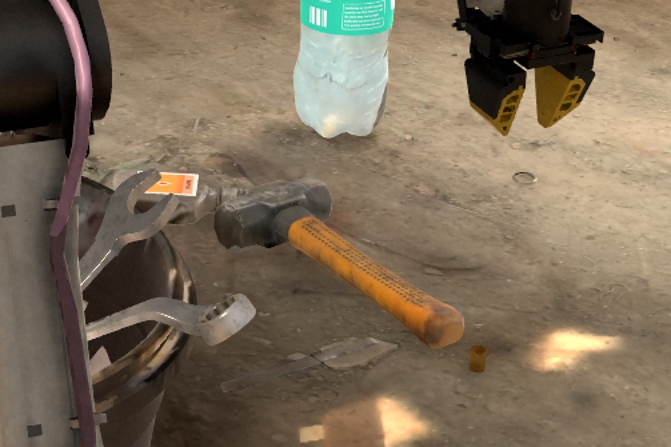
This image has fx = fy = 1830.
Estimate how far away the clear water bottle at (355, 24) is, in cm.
166.9
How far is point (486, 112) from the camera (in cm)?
156.5
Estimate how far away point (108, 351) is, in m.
1.257
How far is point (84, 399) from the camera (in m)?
0.843
